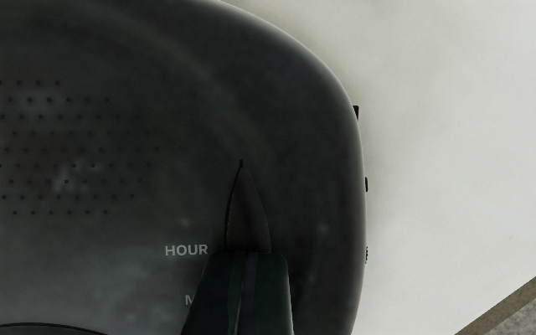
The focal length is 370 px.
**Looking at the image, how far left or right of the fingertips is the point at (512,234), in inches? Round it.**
right 3 in

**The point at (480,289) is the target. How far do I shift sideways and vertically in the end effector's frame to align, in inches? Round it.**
right 3 in, down 1 in

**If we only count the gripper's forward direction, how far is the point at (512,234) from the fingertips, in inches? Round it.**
2 in

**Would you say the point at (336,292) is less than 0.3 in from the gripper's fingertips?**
no

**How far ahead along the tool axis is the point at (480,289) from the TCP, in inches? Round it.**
2 in

